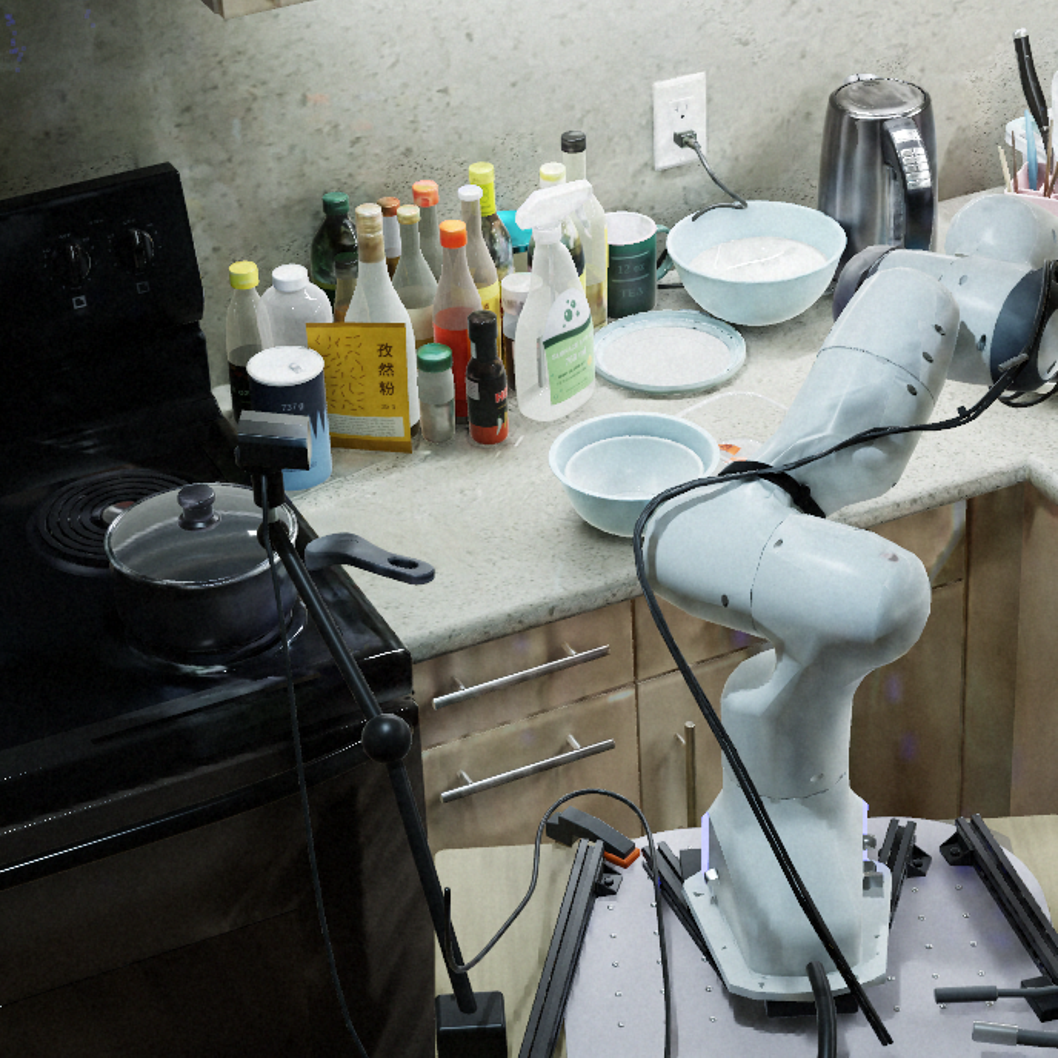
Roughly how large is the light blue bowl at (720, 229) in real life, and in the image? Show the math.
Actual size ≈ 19.8 cm
Opposite edges: (673, 263), (838, 263)
Size in pixels = 838 - 673 = 165 px
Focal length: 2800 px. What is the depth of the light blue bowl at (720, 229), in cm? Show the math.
Distance = focal length × actual size / size in pixels = 2800 × 19.8 / 165 = 336.0 cm
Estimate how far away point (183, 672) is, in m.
2.79
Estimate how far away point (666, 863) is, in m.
2.60
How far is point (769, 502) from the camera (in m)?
2.35
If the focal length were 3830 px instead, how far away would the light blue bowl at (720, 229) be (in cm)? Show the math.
Distance = focal length × actual size / size in pixels = 3830 × 19.8 / 165 = 459.6 cm
